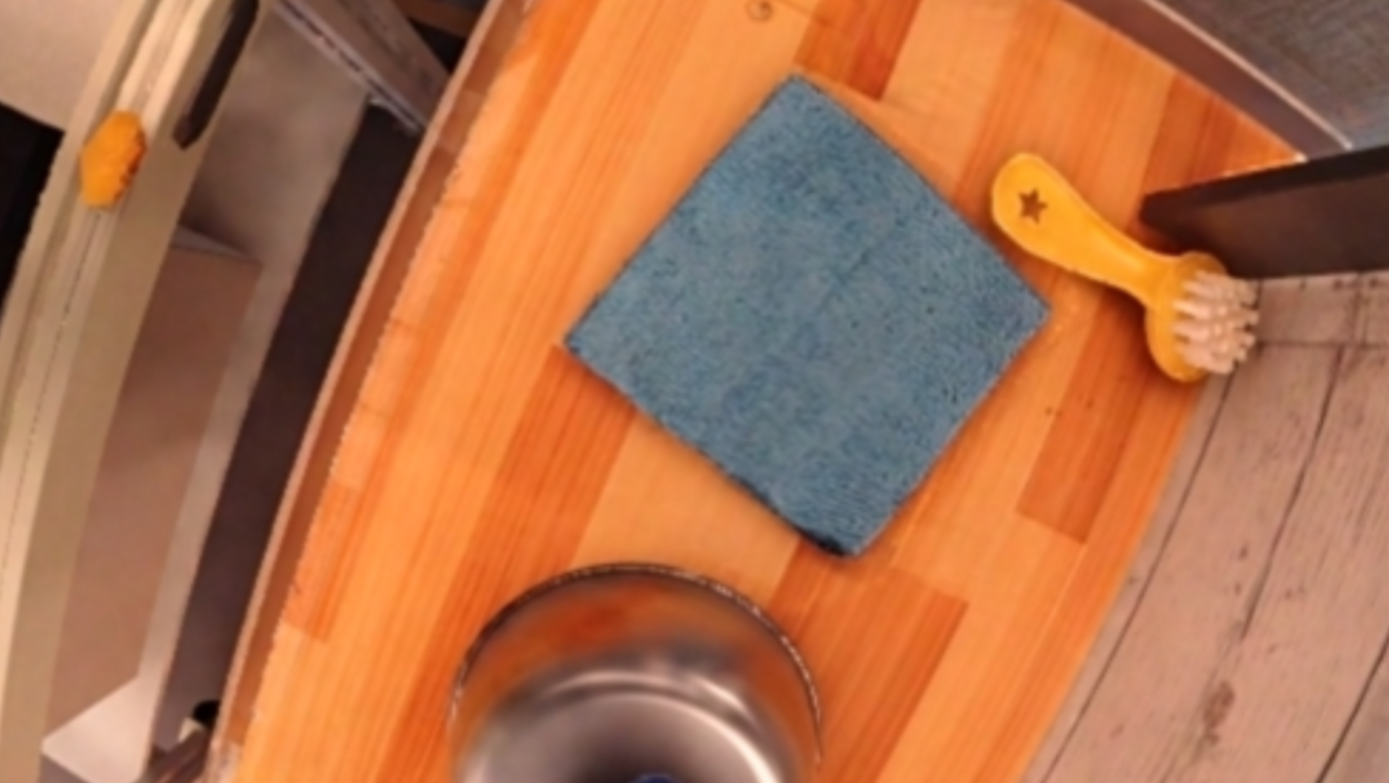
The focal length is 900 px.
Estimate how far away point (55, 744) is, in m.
0.611
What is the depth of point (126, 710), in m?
0.609
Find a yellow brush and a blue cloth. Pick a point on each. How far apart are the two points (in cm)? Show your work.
Yellow brush: at (1071, 240), depth ~ 26.0 cm
Blue cloth: at (798, 360), depth ~ 25.6 cm
Gap in the image plane ~ 9.7 cm
Depth gap = 26.0 - 25.6 = 0.4 cm
Straight-line distance = sqrt(gap in the image plane**2 + depth gap**2) = sqrt(9.7**2 + 0.4**2) = 9.7 cm
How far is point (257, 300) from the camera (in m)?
0.591
